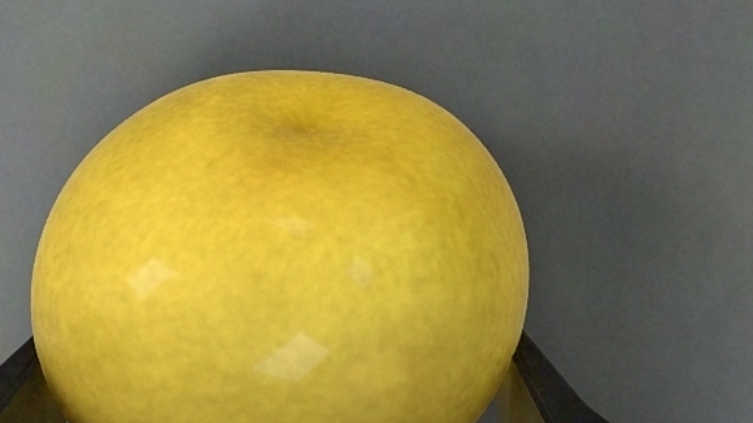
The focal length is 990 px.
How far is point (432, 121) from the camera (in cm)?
14.6
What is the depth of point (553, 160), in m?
0.191
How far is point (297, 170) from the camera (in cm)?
13.1
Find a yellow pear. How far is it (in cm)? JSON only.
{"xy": [292, 219], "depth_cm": 12.6}
